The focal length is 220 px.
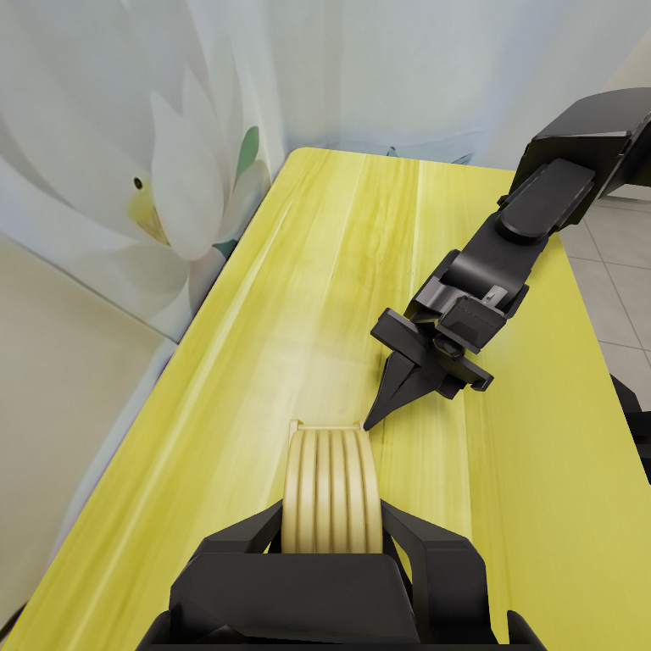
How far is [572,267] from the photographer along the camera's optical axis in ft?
4.383

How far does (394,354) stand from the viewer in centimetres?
18.6

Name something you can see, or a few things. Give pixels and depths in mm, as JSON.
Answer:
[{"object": "pale wooden coaster", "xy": [352, 460], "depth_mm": 135}, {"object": "tan wooden coaster", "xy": [342, 514], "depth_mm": 120}]

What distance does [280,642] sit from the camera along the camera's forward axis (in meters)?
0.056

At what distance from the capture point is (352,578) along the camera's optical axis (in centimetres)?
6.6

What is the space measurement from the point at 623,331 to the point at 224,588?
1925 millimetres

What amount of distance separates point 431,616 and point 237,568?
2.61 inches

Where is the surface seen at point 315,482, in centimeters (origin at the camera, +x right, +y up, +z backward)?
(-0.6, -9.4, -12.9)

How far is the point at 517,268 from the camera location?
0.191m

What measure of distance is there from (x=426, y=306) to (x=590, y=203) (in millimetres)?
262

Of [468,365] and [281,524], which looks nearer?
[281,524]

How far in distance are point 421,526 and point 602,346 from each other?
1.699 m

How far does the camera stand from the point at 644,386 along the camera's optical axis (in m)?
1.008

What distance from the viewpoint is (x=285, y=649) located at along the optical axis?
0.050 metres

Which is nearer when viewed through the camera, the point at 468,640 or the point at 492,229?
the point at 468,640

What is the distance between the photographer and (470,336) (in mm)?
118

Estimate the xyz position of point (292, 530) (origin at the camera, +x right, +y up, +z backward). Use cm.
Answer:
(-1.8, -11.2, -11.8)

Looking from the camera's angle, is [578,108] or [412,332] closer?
[412,332]
